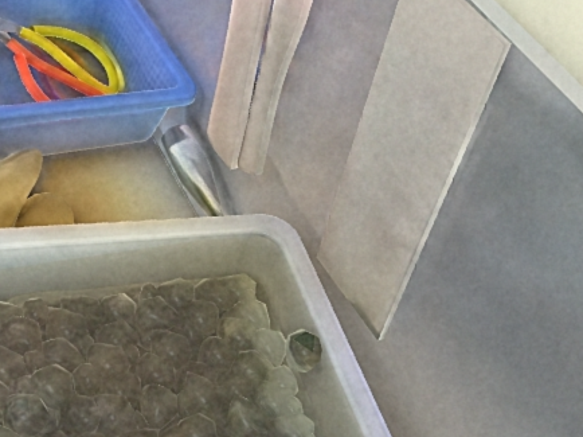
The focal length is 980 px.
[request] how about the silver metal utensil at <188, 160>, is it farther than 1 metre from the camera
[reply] no
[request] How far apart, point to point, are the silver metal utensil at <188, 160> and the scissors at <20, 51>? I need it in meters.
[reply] 0.162 metres
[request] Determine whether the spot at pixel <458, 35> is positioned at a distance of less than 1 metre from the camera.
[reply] yes
